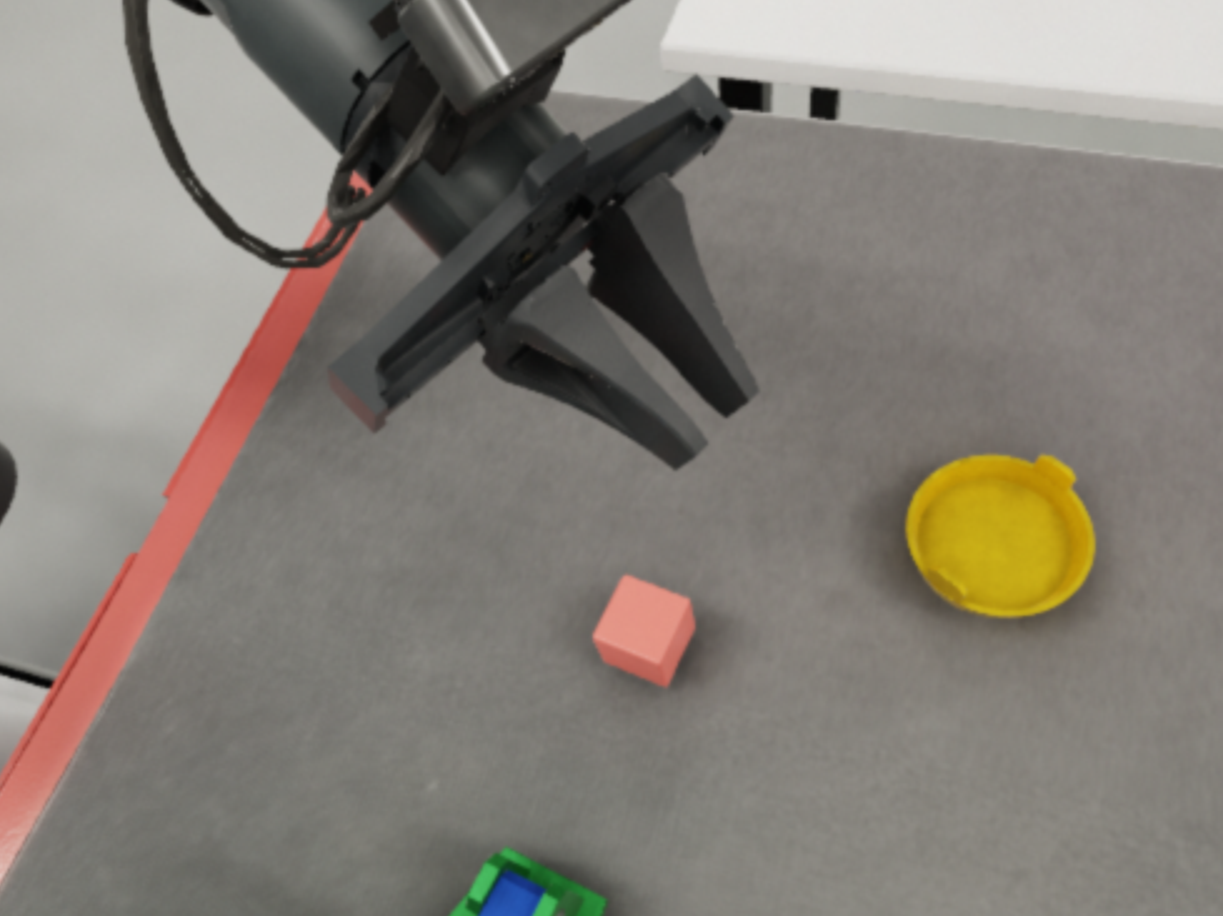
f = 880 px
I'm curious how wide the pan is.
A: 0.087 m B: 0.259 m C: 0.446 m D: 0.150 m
A: 0.087 m
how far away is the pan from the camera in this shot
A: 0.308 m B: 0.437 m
B: 0.437 m
